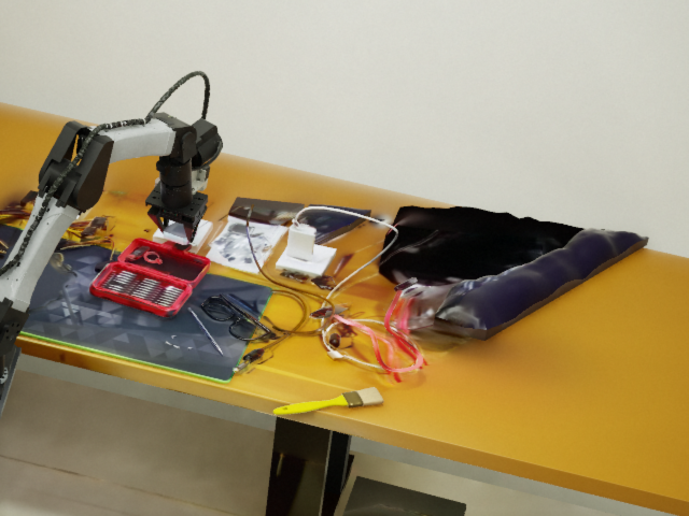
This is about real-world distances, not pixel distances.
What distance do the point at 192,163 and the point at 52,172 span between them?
344mm

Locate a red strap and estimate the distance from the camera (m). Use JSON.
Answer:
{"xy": [410, 283], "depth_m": 3.297}

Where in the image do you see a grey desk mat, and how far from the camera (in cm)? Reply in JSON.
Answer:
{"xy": [52, 321], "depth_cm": 309.3}

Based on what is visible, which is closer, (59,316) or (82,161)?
(82,161)

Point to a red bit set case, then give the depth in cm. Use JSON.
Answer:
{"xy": [167, 286], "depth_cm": 321.6}

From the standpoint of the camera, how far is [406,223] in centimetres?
344.7

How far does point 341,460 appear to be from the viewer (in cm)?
384.1

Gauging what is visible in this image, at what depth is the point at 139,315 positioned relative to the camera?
10.315 ft

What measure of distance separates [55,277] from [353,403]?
0.638 meters

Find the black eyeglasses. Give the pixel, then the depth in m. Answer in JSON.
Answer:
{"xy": [255, 321], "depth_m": 3.137}

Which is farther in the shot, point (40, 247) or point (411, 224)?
point (411, 224)

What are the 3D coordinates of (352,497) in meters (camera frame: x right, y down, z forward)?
(0.016, 0.474, 3.392)

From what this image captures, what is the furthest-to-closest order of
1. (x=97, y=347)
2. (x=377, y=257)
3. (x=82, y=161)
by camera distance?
(x=377, y=257) → (x=97, y=347) → (x=82, y=161)

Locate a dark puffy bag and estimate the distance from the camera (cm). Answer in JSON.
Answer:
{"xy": [545, 280], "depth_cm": 334.6}

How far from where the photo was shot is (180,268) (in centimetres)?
328.6

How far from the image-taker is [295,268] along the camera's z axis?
332.1 cm

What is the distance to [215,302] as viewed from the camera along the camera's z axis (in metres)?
3.210

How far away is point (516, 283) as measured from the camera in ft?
10.816

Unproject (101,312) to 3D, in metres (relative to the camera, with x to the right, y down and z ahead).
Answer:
(-0.444, 0.100, 3.138)

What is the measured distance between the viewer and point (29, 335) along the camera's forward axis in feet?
10.002

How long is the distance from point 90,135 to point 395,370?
683mm

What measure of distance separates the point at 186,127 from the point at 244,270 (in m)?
0.400
